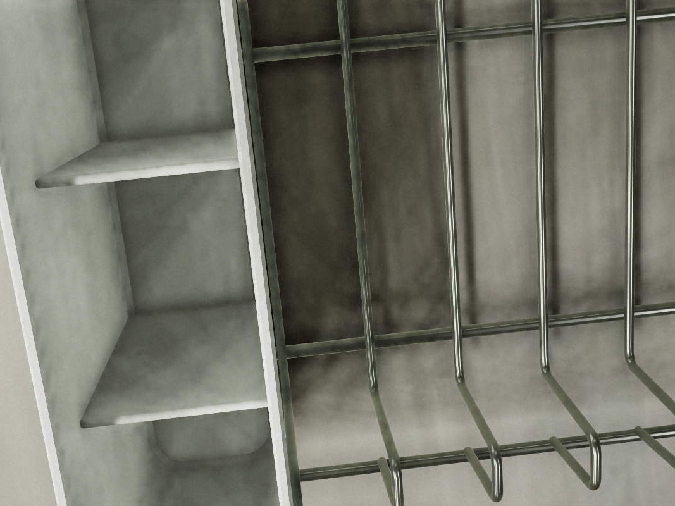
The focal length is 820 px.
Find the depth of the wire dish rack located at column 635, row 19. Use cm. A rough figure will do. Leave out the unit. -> 22
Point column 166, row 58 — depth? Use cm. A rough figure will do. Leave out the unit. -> 21
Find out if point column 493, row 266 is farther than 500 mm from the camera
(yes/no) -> No
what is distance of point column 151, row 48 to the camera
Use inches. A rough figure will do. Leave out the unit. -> 8
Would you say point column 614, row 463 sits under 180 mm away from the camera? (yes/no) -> No
